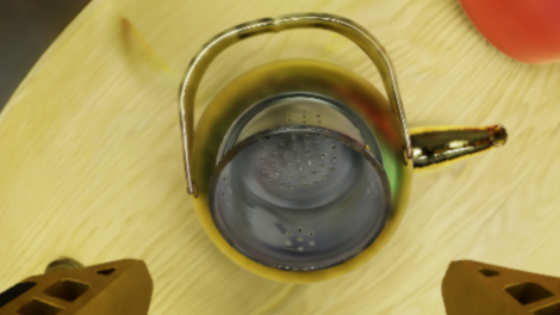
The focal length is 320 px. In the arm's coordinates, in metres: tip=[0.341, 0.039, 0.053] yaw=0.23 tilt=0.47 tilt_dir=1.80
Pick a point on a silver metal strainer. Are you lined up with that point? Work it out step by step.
Silver metal strainer: at (334, 199)
Going straight down, the gripper lands at: (296, 221)
Offset right in the picture ≈ 0.020 m
Offset up in the picture ≈ 0.011 m
Picture right, in the arm's axes = (cos(yaw), sin(yaw)) = (cos(0.23), sin(0.23)) = (0.974, 0.228)
Picture up, in the arm's axes = (-sin(yaw), cos(yaw)) = (-0.228, 0.974)
Move = offset right * picture right + offset up * picture up = 0.020 * (0.974, 0.228) + 0.011 * (-0.228, 0.974) = (0.017, 0.015) m
New position = tip + move = (0.341, 0.039) + (0.017, 0.015) = (0.358, 0.054) m
Distance to move = sqrt(0.017^2 + 0.015^2) = 0.023 m
Lined up (within 0.02 m)? 0.023 >= 0.02, so no
